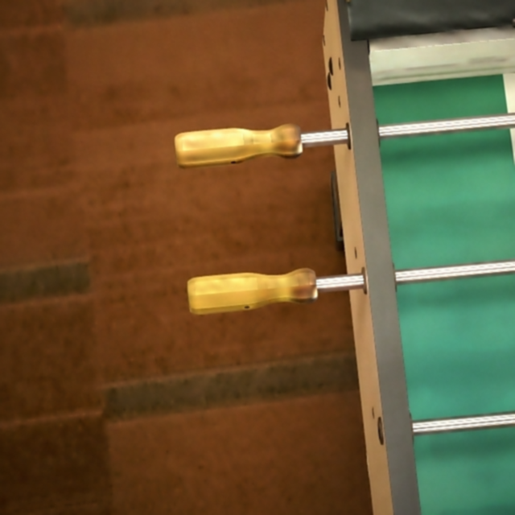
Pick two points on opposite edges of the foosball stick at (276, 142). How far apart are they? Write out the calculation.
Physical size ~ 17.3 cm
Edges: (175, 151), (347, 136)
Size in pixels = sqrt((347 - 175)**2 + (151 - 136)**2) = 173 px
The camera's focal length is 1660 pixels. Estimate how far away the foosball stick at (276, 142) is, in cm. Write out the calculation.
Depth = focal length * physical size / size in pixels = 1660 * 17.3 / 173 = 166.0 cm
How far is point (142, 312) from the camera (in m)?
2.470
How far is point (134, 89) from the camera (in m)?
2.547
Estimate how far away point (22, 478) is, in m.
2.418
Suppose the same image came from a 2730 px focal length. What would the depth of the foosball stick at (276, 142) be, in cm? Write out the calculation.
Depth = focal length * physical size / size in pixels = 2730 * 17.3 / 173 = 273.0 cm
